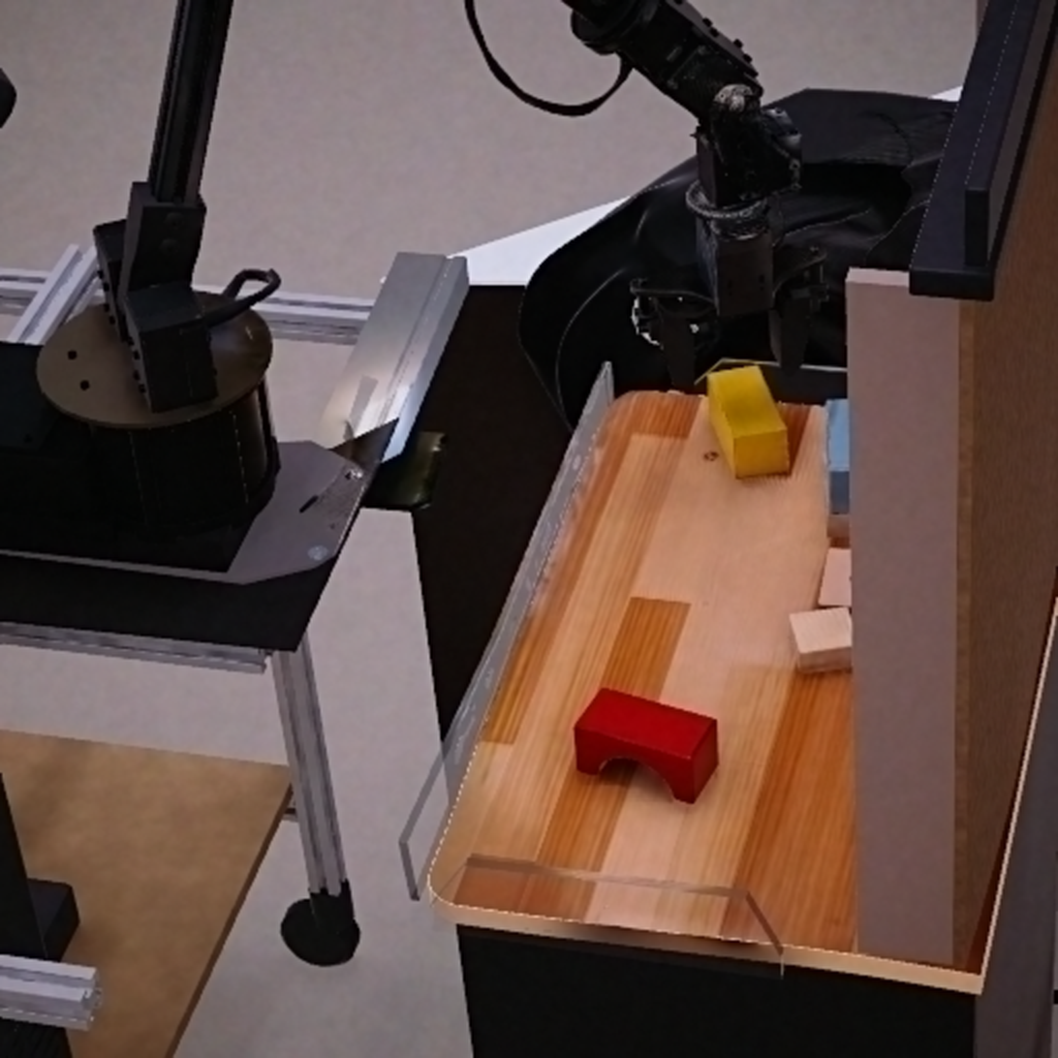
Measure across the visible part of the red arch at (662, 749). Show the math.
Physical size ≈ 7.1 cm
Opposite edges: (574, 723), (719, 766)
Size in pixels = sqrt((719 - 574)^2 + (766 - 723)^2) = 151 px
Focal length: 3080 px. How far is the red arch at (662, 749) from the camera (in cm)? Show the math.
Distance = focal length * physical size / size in pixels = 3080 * 7.1 / 151 = 144.8 cm
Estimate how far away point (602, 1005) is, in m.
1.406
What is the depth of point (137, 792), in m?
2.002
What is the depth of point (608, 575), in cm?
156.0
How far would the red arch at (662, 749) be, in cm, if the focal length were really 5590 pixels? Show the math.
Distance = focal length * physical size / size in pixels = 5590 * 7.1 / 151 = 262.8 cm
